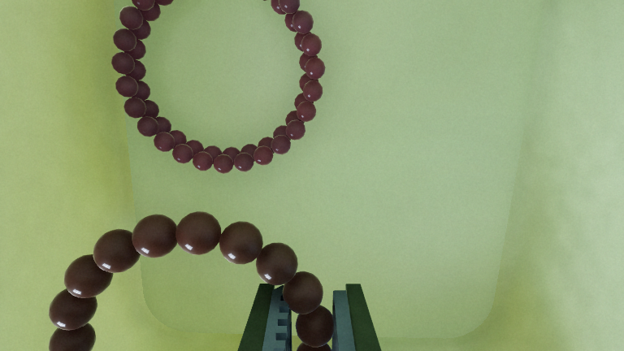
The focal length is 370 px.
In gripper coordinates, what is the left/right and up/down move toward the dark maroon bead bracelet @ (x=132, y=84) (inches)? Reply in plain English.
The alignment correction needed for the dark maroon bead bracelet @ (x=132, y=84) in the tool frame is 2.0 in left and 2.2 in up.
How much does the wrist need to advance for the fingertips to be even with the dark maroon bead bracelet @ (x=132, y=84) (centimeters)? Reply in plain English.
To be level with the dark maroon bead bracelet @ (x=132, y=84), the gripper must still advance 3.2 cm.
